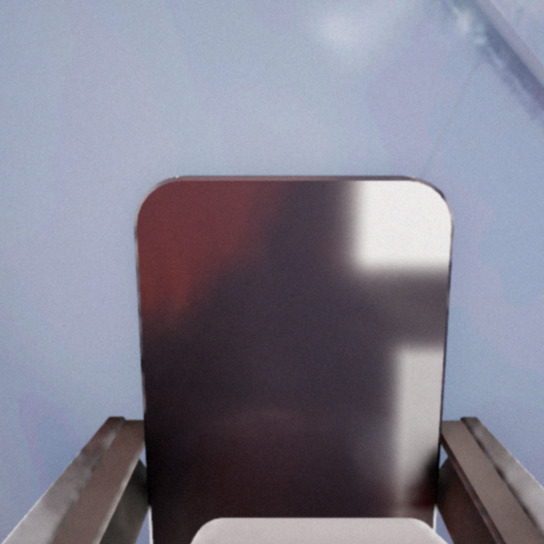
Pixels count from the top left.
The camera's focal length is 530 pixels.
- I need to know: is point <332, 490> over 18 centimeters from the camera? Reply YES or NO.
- NO.
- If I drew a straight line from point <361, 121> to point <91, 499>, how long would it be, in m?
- 0.106 meters.
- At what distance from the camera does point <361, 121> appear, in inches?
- 5.2 inches.
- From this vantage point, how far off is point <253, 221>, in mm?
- 127 millimeters.
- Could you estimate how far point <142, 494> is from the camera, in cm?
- 14.3 centimeters.
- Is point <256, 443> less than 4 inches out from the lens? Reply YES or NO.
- NO.
